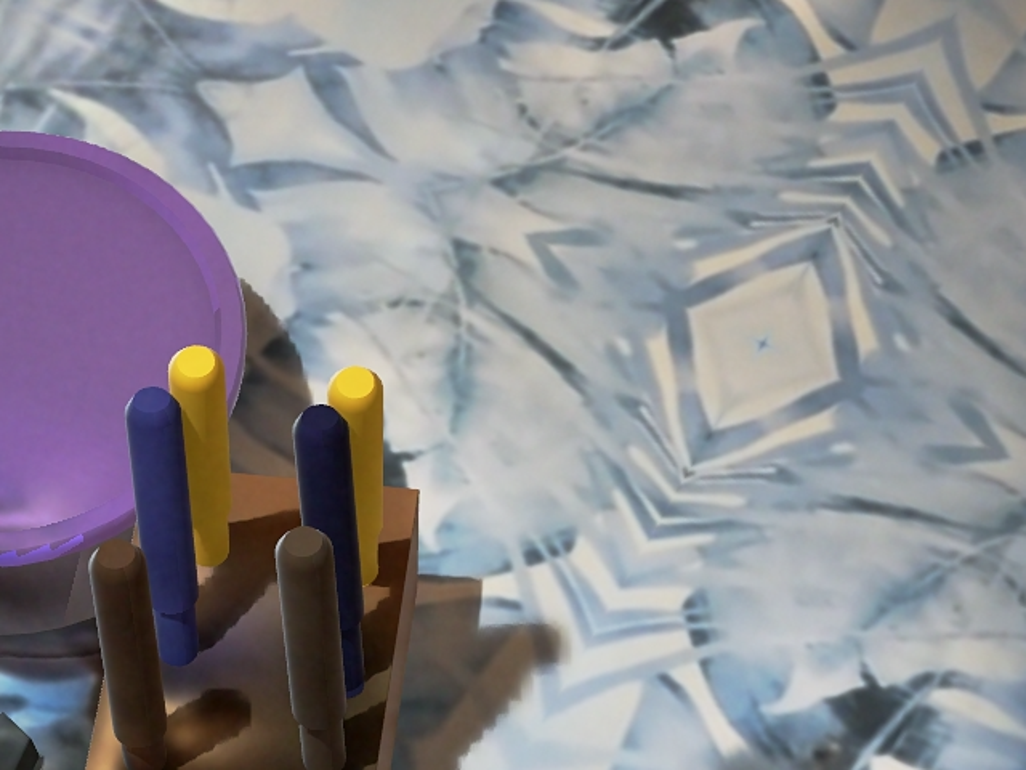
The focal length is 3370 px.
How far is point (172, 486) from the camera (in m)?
0.90
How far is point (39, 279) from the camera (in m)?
1.02
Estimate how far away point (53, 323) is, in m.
1.01
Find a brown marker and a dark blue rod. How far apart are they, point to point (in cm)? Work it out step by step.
Brown marker: pixel (116, 600), depth ≈ 87.1 cm
Dark blue rod: pixel (167, 494), depth ≈ 90.5 cm
Offset across the image ≈ 2.8 cm
Depth offset = 90.5 − 87.1 = 3.4 cm
Total distance = √(offset across the image² + depth offset²) = √(2.8² + 3.4²) = 4.4 cm
